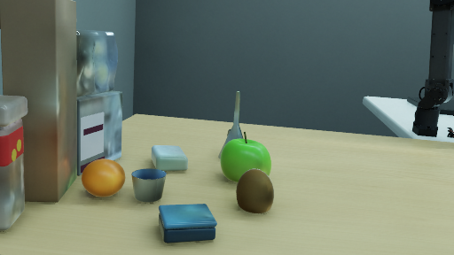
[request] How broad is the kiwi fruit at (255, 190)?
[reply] 5.2cm.
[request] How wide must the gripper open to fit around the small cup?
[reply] 4.4cm.
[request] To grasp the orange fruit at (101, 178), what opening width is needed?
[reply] 5.6cm.
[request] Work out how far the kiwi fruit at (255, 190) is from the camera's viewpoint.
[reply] 56.1cm.
